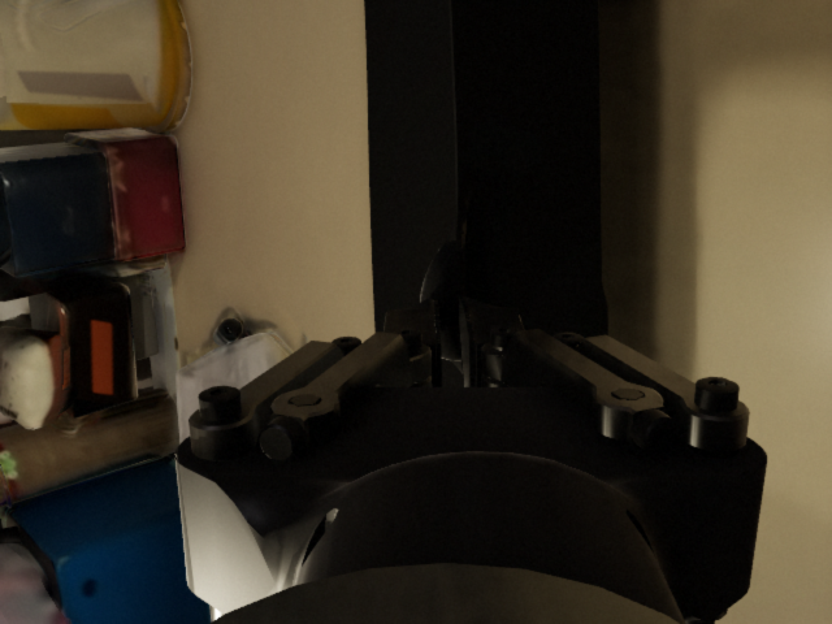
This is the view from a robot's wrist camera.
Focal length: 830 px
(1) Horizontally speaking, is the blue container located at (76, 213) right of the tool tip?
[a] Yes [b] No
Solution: b
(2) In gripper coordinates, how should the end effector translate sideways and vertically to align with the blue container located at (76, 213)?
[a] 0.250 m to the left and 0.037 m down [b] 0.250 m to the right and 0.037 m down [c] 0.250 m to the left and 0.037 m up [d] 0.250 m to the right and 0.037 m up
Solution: a
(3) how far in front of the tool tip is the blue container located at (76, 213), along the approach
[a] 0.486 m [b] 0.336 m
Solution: b
